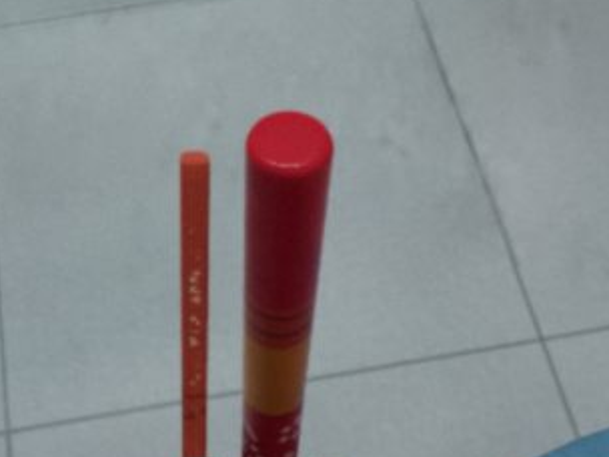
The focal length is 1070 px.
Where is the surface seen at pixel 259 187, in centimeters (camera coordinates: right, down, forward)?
(-0.3, -0.3, 7.5)

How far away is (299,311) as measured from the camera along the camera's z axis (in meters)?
0.087

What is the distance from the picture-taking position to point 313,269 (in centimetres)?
8.4

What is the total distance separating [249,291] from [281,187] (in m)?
0.015

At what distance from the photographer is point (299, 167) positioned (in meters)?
0.073

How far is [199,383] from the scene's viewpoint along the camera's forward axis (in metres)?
0.224

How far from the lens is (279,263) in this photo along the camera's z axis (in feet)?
0.266

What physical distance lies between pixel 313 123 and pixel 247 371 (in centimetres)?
3.0

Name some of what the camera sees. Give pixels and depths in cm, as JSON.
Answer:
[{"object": "red handled chopstick", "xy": [193, 167], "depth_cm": 19.9}]

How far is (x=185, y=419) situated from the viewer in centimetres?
22.8

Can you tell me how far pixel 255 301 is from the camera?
0.086 metres

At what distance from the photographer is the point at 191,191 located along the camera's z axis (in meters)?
0.202

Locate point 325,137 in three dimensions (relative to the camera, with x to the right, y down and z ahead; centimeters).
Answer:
(0.1, -0.6, 7.5)
